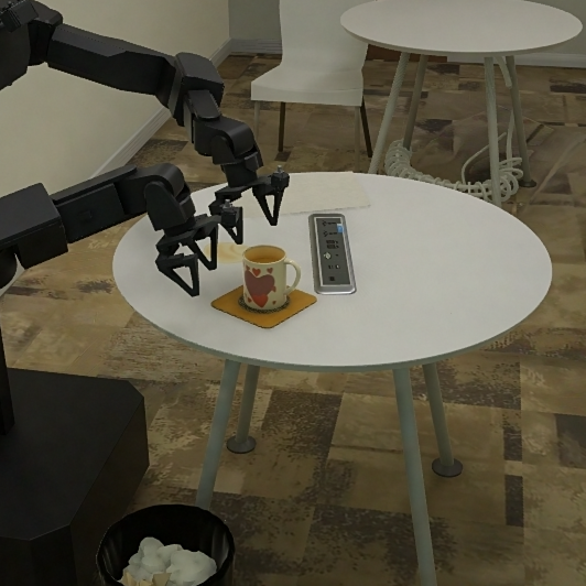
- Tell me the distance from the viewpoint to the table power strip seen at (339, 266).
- Approximately 6.9 ft.
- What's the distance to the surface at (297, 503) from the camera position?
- Approximately 8.5 ft.
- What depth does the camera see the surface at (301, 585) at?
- Approximately 7.7 ft.
